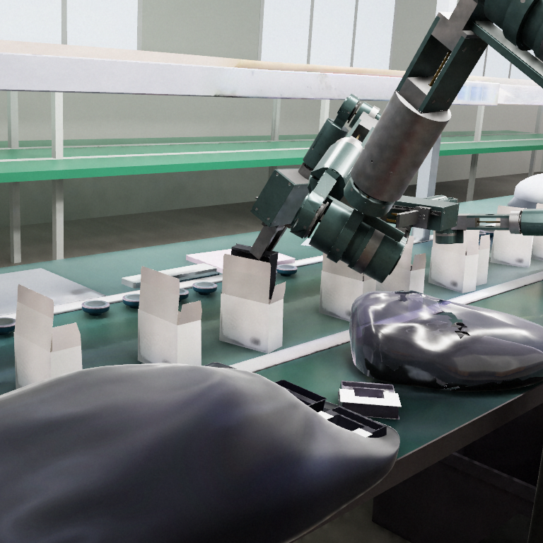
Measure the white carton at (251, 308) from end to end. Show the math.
Actual span ~ 16.2 cm
Endpoints: (249, 348), (255, 259)
Apparent span = sqrt((255 - 249)**2 + (348 - 259)**2) = 89 px
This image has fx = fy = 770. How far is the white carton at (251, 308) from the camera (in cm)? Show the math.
Depth = focal length * actual span / apparent span = 770 * 16.2 / 89 = 140.2 cm
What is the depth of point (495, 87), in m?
1.662
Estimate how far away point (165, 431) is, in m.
0.754
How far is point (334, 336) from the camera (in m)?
1.450
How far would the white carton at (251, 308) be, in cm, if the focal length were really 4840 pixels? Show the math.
Depth = focal length * actual span / apparent span = 4840 * 16.2 / 89 = 881.0 cm
